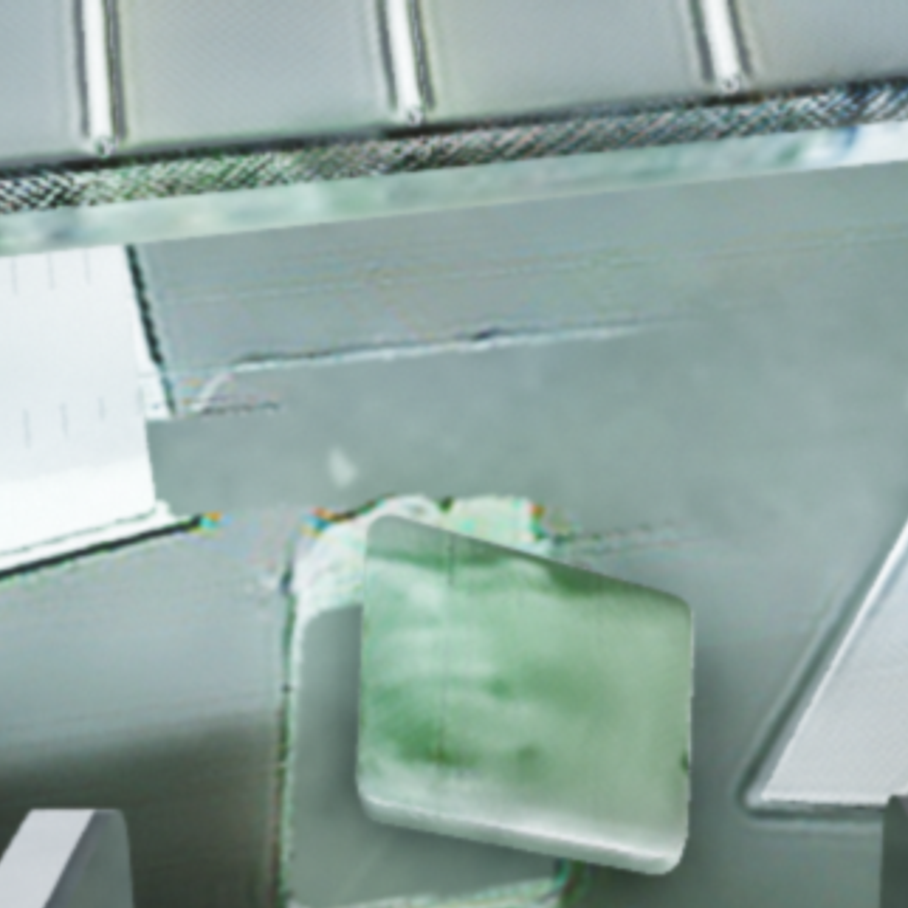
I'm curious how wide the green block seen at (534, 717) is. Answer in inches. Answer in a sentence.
To grasp the green block seen at (534, 717), the gripper must open about 1.6 in.
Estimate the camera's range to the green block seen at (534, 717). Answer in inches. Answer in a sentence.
Seen from the camera, the green block seen at (534, 717) lies at a depth of 8.6 in.
